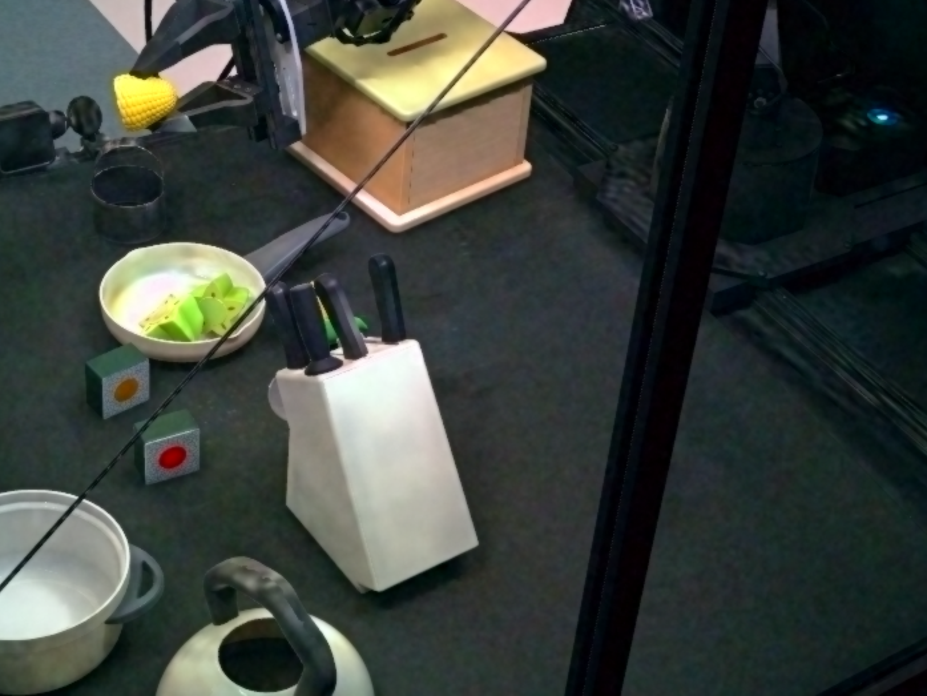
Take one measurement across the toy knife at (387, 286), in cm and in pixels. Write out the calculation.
Real size ~ 5.5 cm
Opposite edges: (384, 344), (389, 255)
Size in the image = sqrt((389 - 384)**2 + (344 - 255)**2) = 89 px
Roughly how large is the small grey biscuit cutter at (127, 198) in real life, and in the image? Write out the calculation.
Real size ~ 8.0 cm
Opposite edges: (126, 137), (129, 243)
Size in the image = sqrt((129 - 126)**2 + (243 - 137)**2) = 106 px
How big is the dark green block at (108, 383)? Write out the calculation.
Real size ~ 4.5 cm
Opposite edges: (86, 394), (148, 366)
Size in the image = sqrt((148 - 86)**2 + (394 - 366)**2) = 68 px
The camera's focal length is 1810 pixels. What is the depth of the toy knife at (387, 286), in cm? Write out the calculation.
Distance from the camera = focal length * real size / size in the image = 1810 * 5.5 / 89 = 111.9 cm
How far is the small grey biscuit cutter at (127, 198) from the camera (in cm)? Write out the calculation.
Distance from the camera = focal length * real size / size in the image = 1810 * 8.0 / 106 = 136.6 cm
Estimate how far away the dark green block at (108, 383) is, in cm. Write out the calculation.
Distance from the camera = focal length * real size / size in the image = 1810 * 4.5 / 68 = 119.8 cm
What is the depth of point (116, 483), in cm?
116.4
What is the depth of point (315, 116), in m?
1.447
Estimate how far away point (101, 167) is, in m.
1.435
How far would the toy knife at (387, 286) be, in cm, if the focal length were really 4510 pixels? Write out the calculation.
Distance from the camera = focal length * real size / size in the image = 4510 * 5.5 / 89 = 278.7 cm
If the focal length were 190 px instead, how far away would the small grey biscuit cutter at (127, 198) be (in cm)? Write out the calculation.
Distance from the camera = focal length * real size / size in the image = 190 * 8.0 / 106 = 14.3 cm
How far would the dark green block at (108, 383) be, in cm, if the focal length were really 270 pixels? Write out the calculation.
Distance from the camera = focal length * real size / size in the image = 270 * 4.5 / 68 = 17.9 cm
